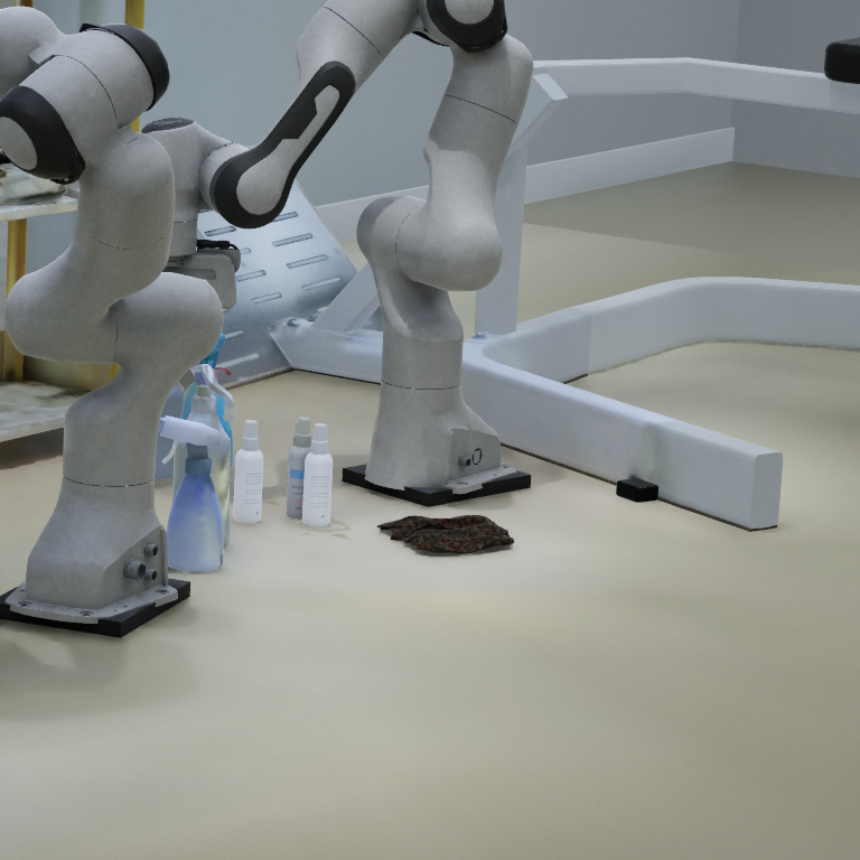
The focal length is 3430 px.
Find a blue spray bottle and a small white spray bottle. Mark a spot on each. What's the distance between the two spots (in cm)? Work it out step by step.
Blue spray bottle: at (194, 492), depth: about 427.6 cm
Small white spray bottle: at (320, 464), depth: about 451.9 cm
Difference in the image plane: about 15.3 cm
Depth difference = 451.9 - 427.6 = 24.3 cm
Straight-line distance = sqrt(difference in the image plane^2 + depth difference^2) = sqrt(15.3^2 + 24.3^2) = 28.7 cm
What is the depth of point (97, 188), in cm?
382.7
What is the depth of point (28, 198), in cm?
469.3
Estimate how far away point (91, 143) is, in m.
3.795
